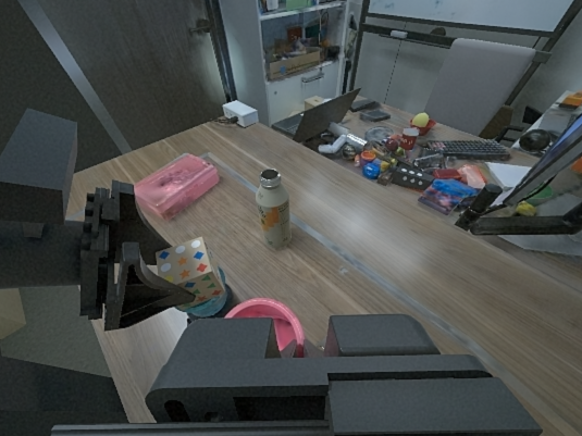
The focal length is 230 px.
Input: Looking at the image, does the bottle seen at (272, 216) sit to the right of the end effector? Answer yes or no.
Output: no
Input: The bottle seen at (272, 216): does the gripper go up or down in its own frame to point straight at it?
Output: down
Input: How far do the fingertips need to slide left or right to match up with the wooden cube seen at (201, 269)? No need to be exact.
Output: 0.11 m left
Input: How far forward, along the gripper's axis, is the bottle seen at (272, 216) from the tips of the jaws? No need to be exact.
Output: around 0.31 m
